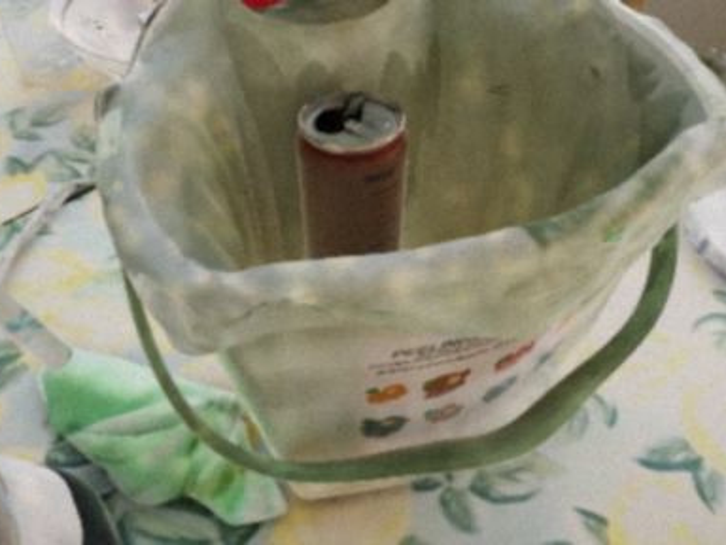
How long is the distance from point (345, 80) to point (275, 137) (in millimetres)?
52

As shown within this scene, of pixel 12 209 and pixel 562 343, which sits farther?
pixel 12 209

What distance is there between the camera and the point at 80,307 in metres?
0.49

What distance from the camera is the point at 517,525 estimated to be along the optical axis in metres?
0.38

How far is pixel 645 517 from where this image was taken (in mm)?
378

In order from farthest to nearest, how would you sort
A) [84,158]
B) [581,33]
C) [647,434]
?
[84,158]
[647,434]
[581,33]

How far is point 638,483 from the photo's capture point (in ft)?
1.29

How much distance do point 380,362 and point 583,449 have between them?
0.20 metres

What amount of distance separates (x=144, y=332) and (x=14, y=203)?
38.8 centimetres

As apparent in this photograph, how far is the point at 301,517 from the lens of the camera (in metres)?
0.38

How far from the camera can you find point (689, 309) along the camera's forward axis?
490 mm

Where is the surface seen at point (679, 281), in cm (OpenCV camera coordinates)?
(24.7, 0.7, 51.1)

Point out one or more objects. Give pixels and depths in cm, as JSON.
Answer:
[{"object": "can", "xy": [360, 152], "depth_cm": 30.8}, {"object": "pale green container", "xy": [554, 192], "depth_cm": 40.4}]

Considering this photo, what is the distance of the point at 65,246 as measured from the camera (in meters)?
0.54

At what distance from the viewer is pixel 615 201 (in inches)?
9.70

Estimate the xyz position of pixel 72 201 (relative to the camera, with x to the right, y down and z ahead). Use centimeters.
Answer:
(-25.6, -6.3, 58.0)

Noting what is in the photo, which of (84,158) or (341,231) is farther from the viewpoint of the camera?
(84,158)

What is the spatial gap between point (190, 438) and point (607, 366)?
24.2cm
